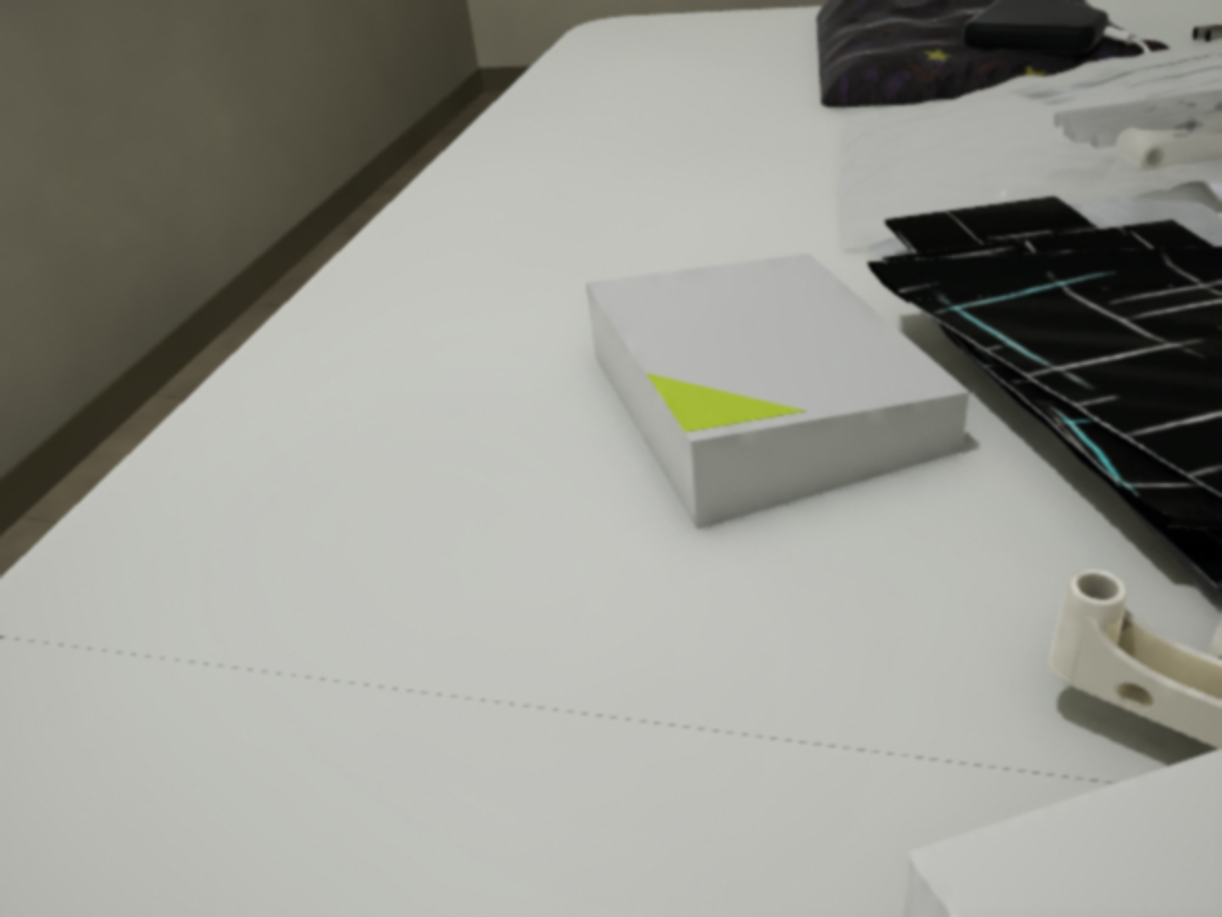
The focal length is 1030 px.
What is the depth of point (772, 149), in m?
0.719
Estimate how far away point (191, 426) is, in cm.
49.7
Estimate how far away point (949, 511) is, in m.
0.389
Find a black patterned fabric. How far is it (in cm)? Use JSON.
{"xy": [1106, 339], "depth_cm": 41.3}
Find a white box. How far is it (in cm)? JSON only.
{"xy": [739, 388], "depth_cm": 40.1}
